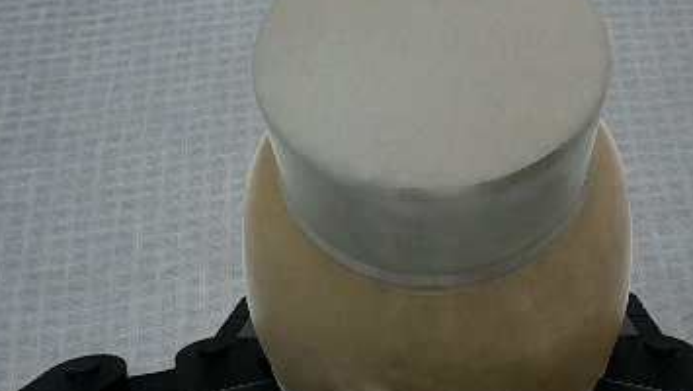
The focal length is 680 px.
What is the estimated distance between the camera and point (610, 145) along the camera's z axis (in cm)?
9.3

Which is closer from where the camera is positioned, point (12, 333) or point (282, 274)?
point (282, 274)

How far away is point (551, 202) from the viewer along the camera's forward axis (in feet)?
0.239

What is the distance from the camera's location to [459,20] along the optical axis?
0.076 m

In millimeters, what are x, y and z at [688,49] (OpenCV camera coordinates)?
(195, -84, 369)

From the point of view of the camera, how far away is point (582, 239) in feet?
0.272

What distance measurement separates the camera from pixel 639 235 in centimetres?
33.2

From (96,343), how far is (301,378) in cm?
27.9

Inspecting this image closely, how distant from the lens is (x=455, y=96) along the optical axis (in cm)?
7.0

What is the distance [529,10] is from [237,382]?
0.220 ft

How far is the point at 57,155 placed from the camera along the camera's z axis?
390 millimetres

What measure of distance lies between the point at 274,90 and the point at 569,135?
0.101ft

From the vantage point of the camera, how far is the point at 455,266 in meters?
0.077

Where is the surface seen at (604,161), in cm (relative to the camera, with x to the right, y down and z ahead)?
(3.5, -0.5, 8.9)

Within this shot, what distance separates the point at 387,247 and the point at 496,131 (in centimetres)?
1.8

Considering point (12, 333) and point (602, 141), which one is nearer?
point (602, 141)

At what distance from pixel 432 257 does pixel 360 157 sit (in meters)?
0.015

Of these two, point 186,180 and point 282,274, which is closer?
point 282,274

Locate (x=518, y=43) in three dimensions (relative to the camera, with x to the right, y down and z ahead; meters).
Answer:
(0.019, -0.017, 0.073)

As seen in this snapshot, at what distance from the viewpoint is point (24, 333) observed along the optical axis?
0.354 m

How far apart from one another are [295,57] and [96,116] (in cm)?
34.8
